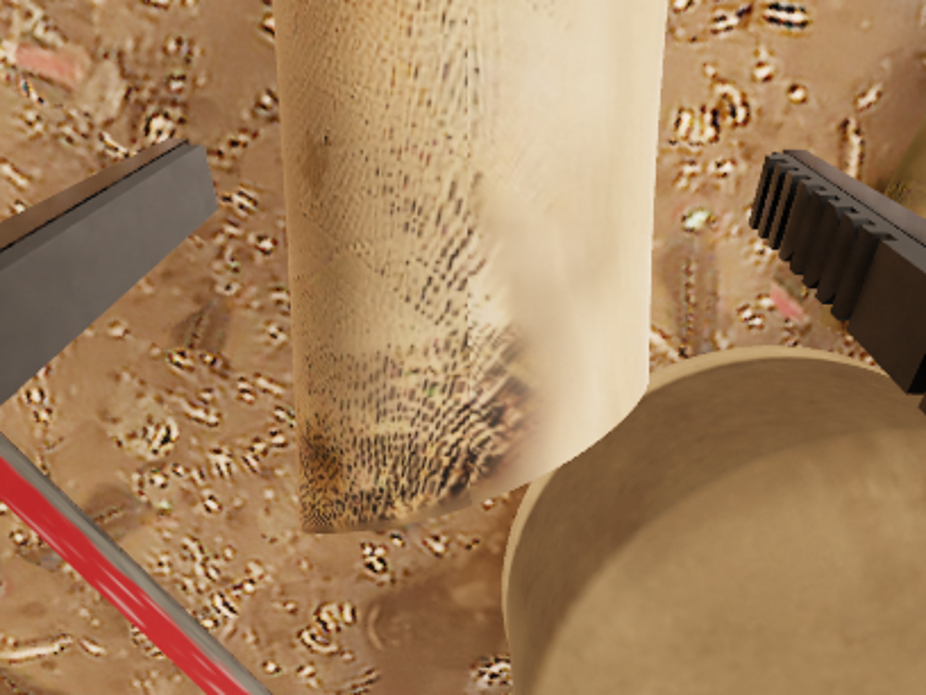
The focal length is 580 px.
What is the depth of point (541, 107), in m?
0.10
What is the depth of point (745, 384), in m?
0.17
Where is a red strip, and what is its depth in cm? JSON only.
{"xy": [200, 648], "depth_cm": 21.7}
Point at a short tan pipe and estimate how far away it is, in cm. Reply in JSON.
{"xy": [430, 116], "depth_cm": 10.4}
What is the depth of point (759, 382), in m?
0.17
